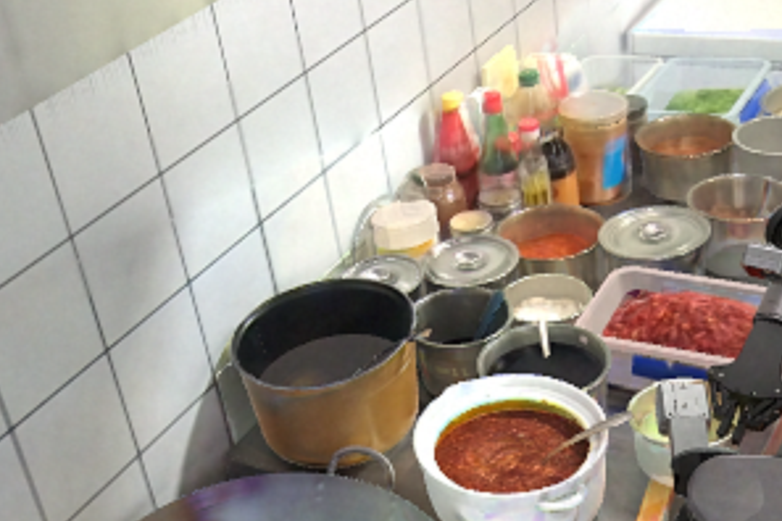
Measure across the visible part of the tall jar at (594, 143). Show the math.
Physical size ~ 17.9 cm
Endpoints: (593, 92), (597, 204)
Apparent size = sqrt((597 - 593)**2 + (204 - 92)**2) = 112 px
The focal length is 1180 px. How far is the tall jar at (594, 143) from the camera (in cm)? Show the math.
Distance = focal length * physical size / apparent size = 1180 * 17.9 / 112 = 188.6 cm
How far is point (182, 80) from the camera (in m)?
1.377
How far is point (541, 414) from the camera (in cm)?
135.0
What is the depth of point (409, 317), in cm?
148.8
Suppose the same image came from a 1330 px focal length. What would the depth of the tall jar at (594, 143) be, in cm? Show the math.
Distance = focal length * physical size / apparent size = 1330 * 17.9 / 112 = 212.6 cm
